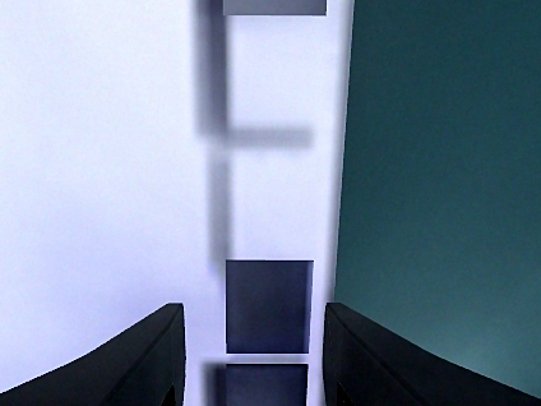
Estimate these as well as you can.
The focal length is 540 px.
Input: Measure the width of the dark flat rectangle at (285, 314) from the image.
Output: 16 mm.
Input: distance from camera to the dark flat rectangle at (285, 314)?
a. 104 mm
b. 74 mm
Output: a. 104 mm
